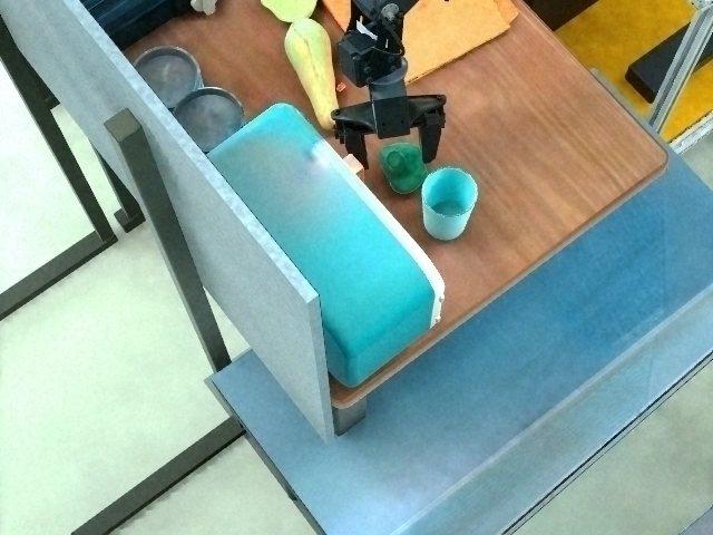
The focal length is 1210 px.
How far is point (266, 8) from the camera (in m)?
1.237
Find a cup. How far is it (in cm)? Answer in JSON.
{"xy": [447, 193], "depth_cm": 114.0}
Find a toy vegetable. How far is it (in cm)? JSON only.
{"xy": [311, 37], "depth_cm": 117.8}
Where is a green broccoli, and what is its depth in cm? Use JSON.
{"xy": [406, 180], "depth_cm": 114.0}
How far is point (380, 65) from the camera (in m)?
1.008
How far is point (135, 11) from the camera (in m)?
1.189
